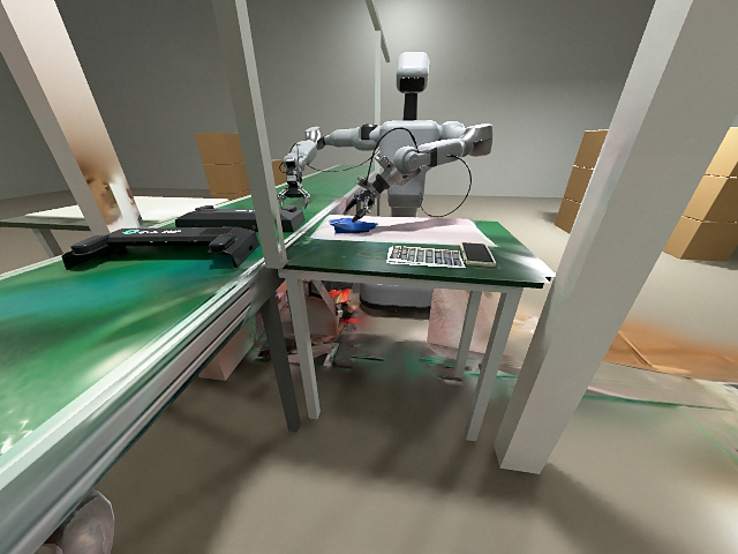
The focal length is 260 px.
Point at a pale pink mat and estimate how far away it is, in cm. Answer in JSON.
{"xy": [412, 231], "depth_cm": 102.2}
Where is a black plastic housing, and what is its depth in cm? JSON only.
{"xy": [74, 257], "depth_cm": 76.2}
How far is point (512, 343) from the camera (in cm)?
161.0
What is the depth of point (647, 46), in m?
0.479
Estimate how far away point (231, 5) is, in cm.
50.4
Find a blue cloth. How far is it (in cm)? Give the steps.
Position in the image: (341, 227)
Edge pixels: (332, 225), (377, 225)
Size in pixels = 377 - 332 = 45 px
Actual size ≈ 18.0 cm
Distance from the camera = focal length · actual size / size in pixels = 260 · 18.0 / 45 = 104.0 cm
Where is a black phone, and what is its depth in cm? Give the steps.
Position in the image: (483, 257)
Edge pixels: (462, 254), (490, 254)
Size in pixels = 490 - 462 = 28 px
Actual size ≈ 8.8 cm
Distance from the camera = focal length · actual size / size in pixels = 260 · 8.8 / 28 = 81.7 cm
